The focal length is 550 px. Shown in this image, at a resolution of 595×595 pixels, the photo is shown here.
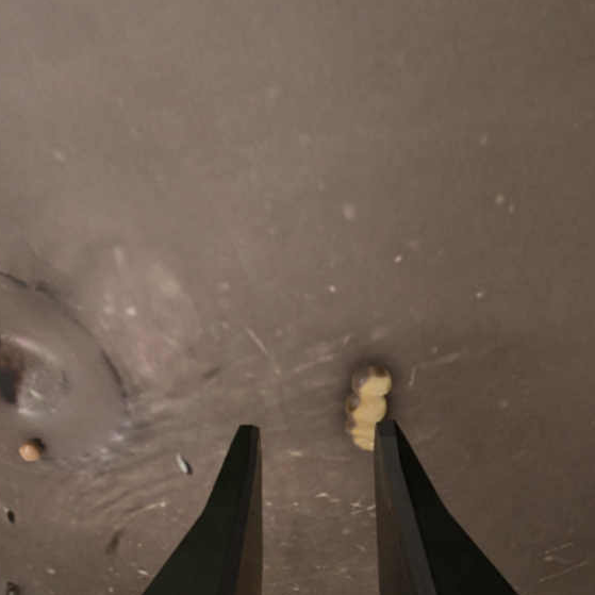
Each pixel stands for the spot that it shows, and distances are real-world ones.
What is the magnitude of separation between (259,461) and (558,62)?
0.425 ft

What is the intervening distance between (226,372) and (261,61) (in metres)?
0.10

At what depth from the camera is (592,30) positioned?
5.69 inches

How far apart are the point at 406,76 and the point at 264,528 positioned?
185mm

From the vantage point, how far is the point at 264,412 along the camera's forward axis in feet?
0.67

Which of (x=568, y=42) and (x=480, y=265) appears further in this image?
(x=480, y=265)

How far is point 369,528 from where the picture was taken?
232 millimetres

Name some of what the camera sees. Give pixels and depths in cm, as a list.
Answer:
- dental bridge (360,420): 19.4 cm

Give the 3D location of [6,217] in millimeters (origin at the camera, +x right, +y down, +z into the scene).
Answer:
(-91, -25, 172)

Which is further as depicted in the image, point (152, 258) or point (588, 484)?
point (588, 484)

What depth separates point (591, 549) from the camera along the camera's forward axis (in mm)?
235

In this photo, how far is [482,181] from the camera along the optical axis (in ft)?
0.54

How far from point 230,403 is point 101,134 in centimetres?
10.2

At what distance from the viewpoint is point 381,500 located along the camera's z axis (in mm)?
120

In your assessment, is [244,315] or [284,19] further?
[244,315]

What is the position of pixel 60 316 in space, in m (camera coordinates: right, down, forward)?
(-0.081, 0.007, 0.188)

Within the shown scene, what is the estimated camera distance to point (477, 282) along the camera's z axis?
0.18 meters

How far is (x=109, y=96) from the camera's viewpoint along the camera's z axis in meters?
0.15
